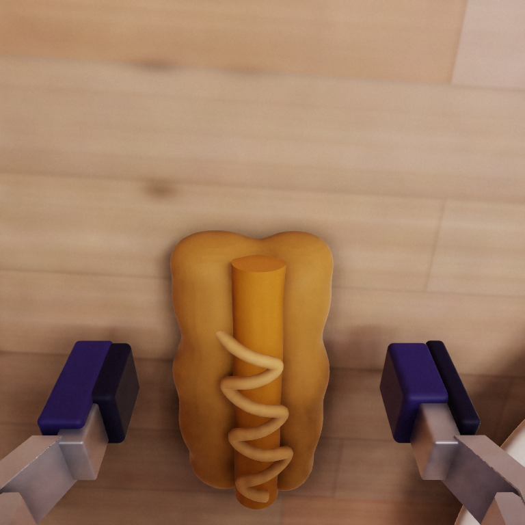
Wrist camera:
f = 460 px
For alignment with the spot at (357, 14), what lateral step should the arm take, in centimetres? right 2.7 centimetres
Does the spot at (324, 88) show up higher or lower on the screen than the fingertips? higher
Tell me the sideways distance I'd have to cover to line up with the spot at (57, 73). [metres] left 0.058 metres
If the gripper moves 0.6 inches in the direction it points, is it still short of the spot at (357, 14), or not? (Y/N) Y
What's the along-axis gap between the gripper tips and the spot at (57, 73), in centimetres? 3.5 centimetres
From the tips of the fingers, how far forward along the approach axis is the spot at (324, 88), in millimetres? 35 millimetres
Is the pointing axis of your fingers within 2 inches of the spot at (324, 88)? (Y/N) N
